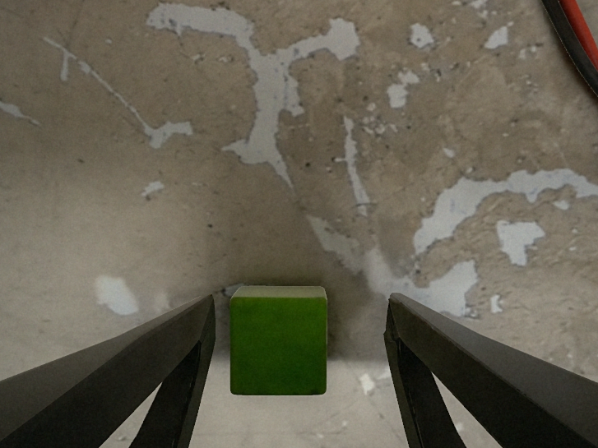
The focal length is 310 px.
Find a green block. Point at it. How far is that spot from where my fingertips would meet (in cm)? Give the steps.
Where the fingertips would meet: at (299, 317), depth ≈ 9.4 cm
Green block: at (297, 366), depth ≈ 9.3 cm
Ahead = object depth − fingertip depth = 9.3 − 9.4 = -0.1 cm
Right of the fingertips ≈ -0.1 cm
Down from the fingertips ≈ 1.4 cm
Straight-line distance = √(ahead² + right² + down²) = √((-0.1)² + (-0.1)² + 1.4²) = 1.4 cm
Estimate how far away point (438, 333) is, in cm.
5.9
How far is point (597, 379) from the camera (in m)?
0.108
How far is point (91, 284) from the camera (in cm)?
10.8
